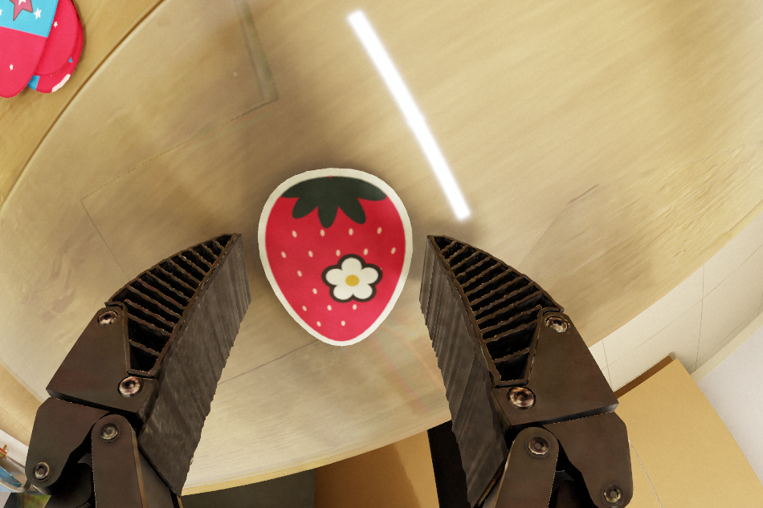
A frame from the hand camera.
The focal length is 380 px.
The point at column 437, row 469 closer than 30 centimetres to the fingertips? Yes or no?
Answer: No.
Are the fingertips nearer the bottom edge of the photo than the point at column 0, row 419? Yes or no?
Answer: No.
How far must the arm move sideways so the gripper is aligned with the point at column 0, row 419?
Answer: Left 32.8 centimetres.
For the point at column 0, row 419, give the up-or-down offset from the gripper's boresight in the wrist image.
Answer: Down 19.4 centimetres.
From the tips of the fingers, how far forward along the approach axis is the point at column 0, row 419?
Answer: ~0.9 centimetres.
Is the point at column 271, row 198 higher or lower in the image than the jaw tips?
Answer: Higher.
